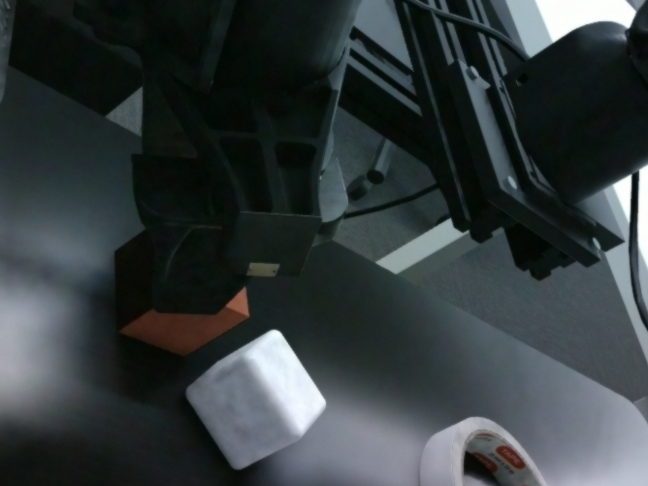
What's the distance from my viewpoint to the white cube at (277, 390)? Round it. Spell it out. Thirty-five centimetres.
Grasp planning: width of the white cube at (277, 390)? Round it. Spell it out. Four centimetres.
